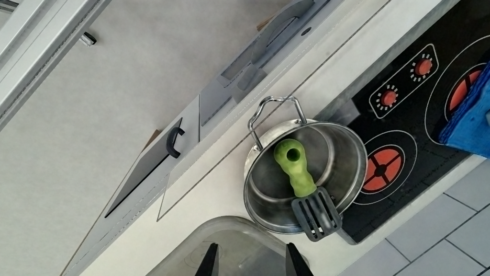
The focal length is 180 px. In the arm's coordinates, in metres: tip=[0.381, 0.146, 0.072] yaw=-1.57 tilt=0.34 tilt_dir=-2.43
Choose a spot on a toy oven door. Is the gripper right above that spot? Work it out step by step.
Toy oven door: at (277, 28)
Where the gripper would land: (225, 157)
Gap right in the picture ~ 0.139 m
Gap up in the picture ~ 0.135 m
Picture right, in the arm's axes = (cos(yaw), sin(yaw)) = (cos(-1.57), sin(-1.57)) = (0.001, -1.000)
Picture up, in the arm's axes = (-sin(yaw), cos(yaw)) = (1.000, 0.001)
Move = gap right * picture right + gap up * picture up = 0.139 * (0.001, -1.000) + 0.135 * (1.000, 0.001) = (0.135, -0.139) m
New position = tip + move = (0.381, 0.146) + (0.135, -0.139) = (0.516, 0.007) m
Distance to move = sqrt(0.135**2 + (-0.139)**2) = 0.194 m
Lined up (within 0.02 m)? 0.194 >= 0.02, so no
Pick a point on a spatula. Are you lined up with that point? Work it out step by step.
Spatula: at (299, 165)
Where the gripper would land: (225, 157)
Gap right in the picture ~ 0.051 m
Gap up in the picture ~ 0.003 m
Picture right, in the arm's axes = (cos(yaw), sin(yaw)) = (cos(-1.57), sin(-1.57)) = (0.001, -1.000)
Picture up, in the arm's axes = (-sin(yaw), cos(yaw)) = (1.000, 0.001)
Move = gap right * picture right + gap up * picture up = 0.051 * (0.001, -1.000) + 0.003 * (1.000, 0.001) = (0.003, -0.051) m
New position = tip + move = (0.381, 0.146) + (0.003, -0.051) = (0.384, 0.095) m
Distance to move = sqrt(0.003**2 + (-0.051)**2) = 0.051 m
Lined up (within 0.02 m)? 0.051 >= 0.02, so no
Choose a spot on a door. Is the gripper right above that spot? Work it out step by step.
Door: at (172, 143)
Where the gripper would land: (225, 157)
Gap right in the picture ~ -0.058 m
Gap up in the picture ~ -0.025 m (as if seen from straight overhead; perspective puts the point's pixel above the landing spot)
Picture right, in the arm's axes = (cos(yaw), sin(yaw)) = (cos(-1.57), sin(-1.57)) = (0.001, -1.000)
Picture up, in the arm's axes = (-sin(yaw), cos(yaw)) = (1.000, 0.001)
Move = gap right * picture right + gap up * picture up = -0.058 * (0.001, -1.000) + (-0.025) * (1.000, 0.001) = (-0.025, 0.058) m
New position = tip + move = (0.381, 0.146) + (-0.025, 0.058) = (0.356, 0.204) m
Distance to move = sqrt((-0.025)**2 + 0.058**2) = 0.063 m
Lined up (within 0.02 m)? 0.063 >= 0.02, so no
